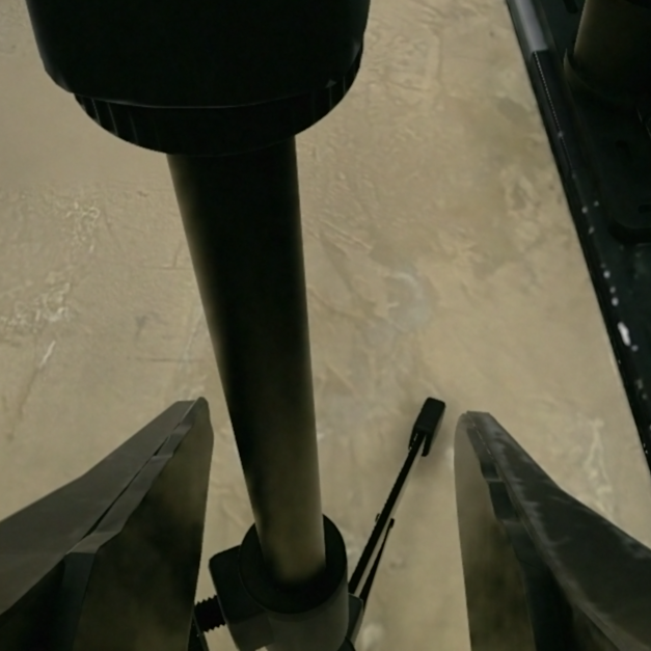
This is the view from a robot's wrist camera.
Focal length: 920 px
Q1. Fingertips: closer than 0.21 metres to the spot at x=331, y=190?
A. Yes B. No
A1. B.

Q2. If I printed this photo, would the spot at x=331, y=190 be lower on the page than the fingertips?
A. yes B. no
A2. B.

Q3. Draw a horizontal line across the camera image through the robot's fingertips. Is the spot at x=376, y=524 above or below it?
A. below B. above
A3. A.

